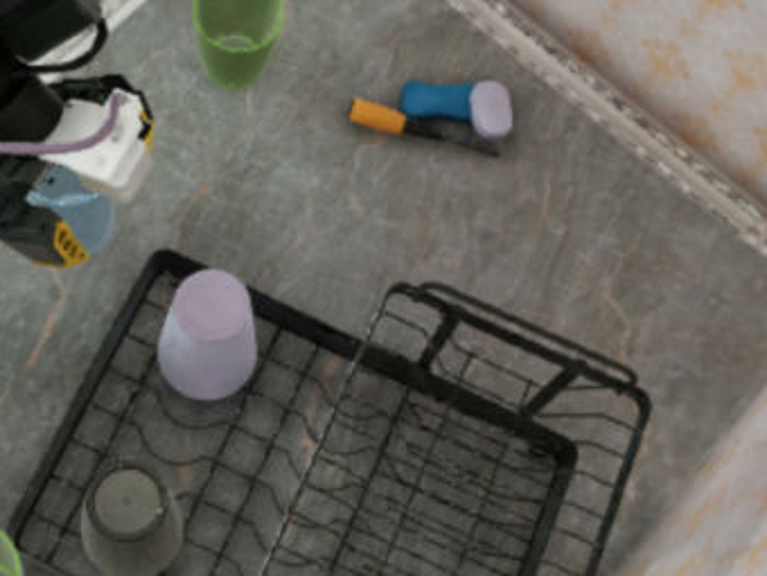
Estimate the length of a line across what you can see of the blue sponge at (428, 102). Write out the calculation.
True size ≈ 7.1 cm
Endpoints: (399, 101), (471, 104)
Apparent size = sqrt((471 - 399)^2 + (104 - 101)^2) = 72 px
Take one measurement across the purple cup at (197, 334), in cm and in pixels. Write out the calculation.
True size ≈ 8.1 cm
Endpoints: (160, 334), (254, 334)
Apparent size = 254 - 160 = 94 px
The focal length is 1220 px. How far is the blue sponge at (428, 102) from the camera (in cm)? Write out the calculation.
Distance from the camera = focal length * true size / apparent size = 1220 * 7.1 / 72 = 120.3 cm
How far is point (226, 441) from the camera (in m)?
1.053
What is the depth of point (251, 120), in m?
1.188
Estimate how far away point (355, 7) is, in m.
1.242
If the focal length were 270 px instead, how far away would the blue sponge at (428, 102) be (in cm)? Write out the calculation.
Distance from the camera = focal length * true size / apparent size = 270 * 7.1 / 72 = 26.6 cm
